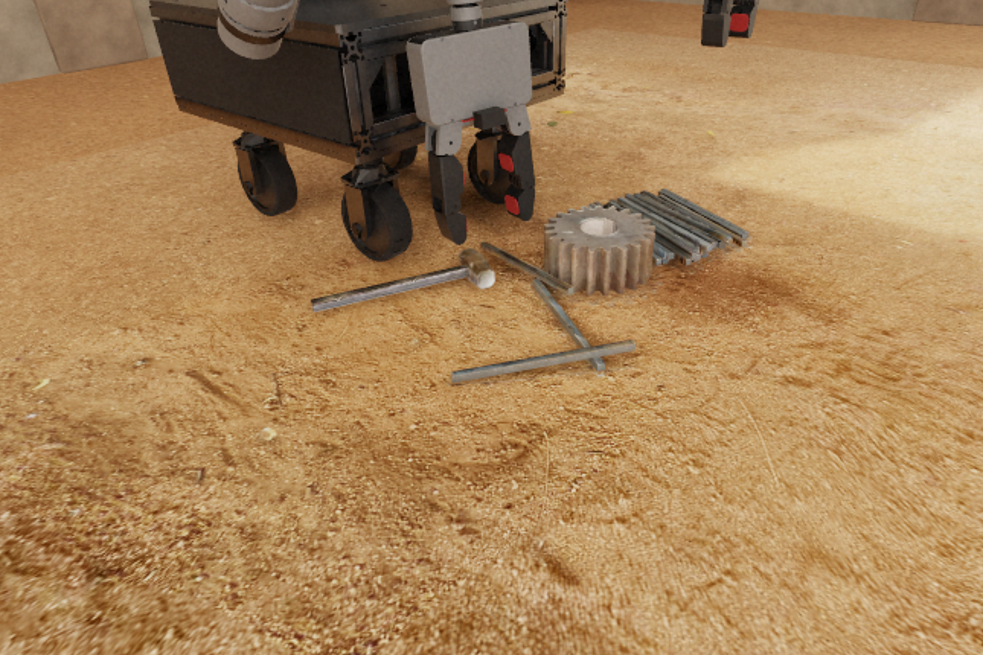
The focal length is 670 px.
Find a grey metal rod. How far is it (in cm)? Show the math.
Position in the image: (598, 352)
Endpoints: (451, 377), (635, 344)
Size in the image = sqrt((635 - 451)**2 + (377 - 344)**2) = 187 px
Real size ~ 25.0 cm
Distance = focal length * real size / size in the image = 670 * 25.0 / 187 = 89.6 cm
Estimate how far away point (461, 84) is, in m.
0.925
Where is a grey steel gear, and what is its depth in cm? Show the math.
Position in the image: (614, 256)
Endpoints: (544, 250), (653, 250)
Size in the image = 653 - 544 = 109 px
Real size ~ 17.6 cm
Distance = focal length * real size / size in the image = 670 * 17.6 / 109 = 108.2 cm
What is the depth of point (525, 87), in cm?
98.7
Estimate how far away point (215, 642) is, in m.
0.549
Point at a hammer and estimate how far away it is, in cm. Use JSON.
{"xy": [471, 259], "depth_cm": 108.7}
